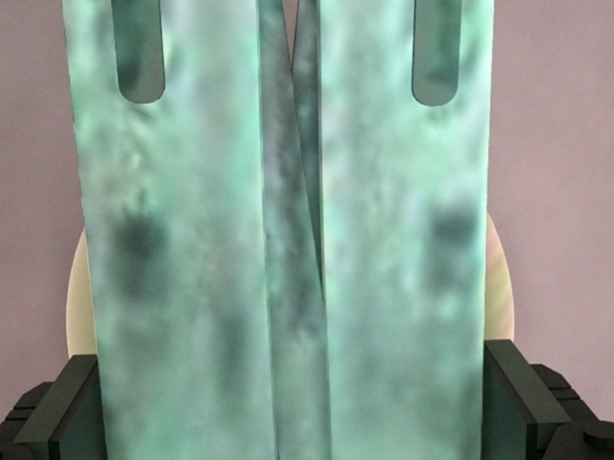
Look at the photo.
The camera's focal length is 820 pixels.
Point (309,304) — depth?
about 13.6 cm
In this photo, does point (382,202) lie less than 20 cm from the point the shot was taken from? (Y/N)
Y
Point (400,356) — depth?
about 13.7 cm
depth of point (323,101)
about 12.6 cm
Depth estimate for point (193,2), please.
about 12.1 cm
